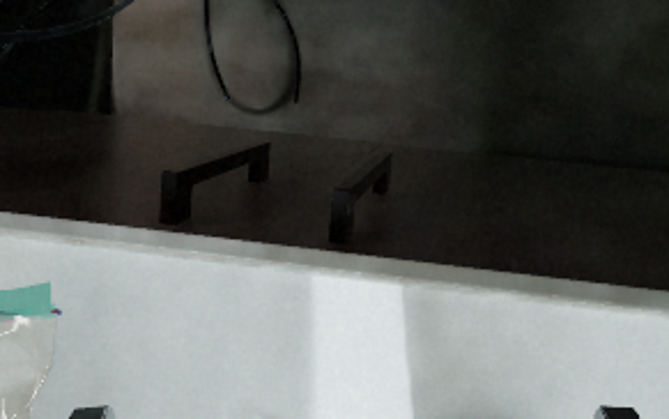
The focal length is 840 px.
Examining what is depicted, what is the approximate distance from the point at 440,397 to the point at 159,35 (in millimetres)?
1012

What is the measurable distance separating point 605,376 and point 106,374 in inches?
9.60

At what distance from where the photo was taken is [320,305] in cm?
39.8

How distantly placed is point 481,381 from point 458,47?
88.9 centimetres

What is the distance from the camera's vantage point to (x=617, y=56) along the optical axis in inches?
46.42

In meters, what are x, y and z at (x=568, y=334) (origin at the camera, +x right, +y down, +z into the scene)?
(0.107, 0.057, 0.380)

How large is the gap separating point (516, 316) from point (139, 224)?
0.793 feet

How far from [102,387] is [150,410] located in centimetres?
2.8

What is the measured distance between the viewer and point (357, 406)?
15.85 inches

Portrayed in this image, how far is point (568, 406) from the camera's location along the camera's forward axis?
38.5cm

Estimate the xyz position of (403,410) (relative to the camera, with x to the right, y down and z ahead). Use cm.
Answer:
(3.3, 9.7, 39.9)

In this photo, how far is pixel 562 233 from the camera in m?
0.593

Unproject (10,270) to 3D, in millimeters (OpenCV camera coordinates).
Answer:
(-164, 31, 423)

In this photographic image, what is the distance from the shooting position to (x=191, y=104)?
1296 millimetres

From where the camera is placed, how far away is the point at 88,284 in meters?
0.417

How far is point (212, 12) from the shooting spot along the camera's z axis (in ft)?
4.161

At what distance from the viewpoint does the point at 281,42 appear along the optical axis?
125.7 cm
